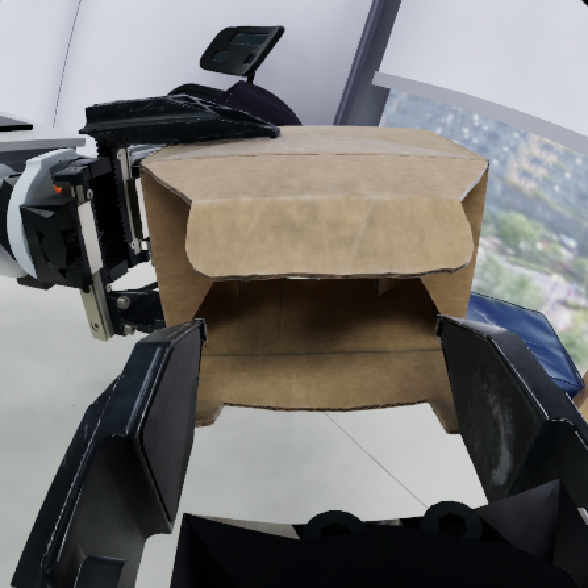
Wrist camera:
> Is the surface at [507, 116] out past 0.4m from the camera? True or false?
True.
> The surface at [24, 233] is how far from the camera? A rough figure will do.
0.16m.
> In the actual world, the surface at [386, 37] is how far from the surface at [24, 233]? A rough figure will do.
1.08m.
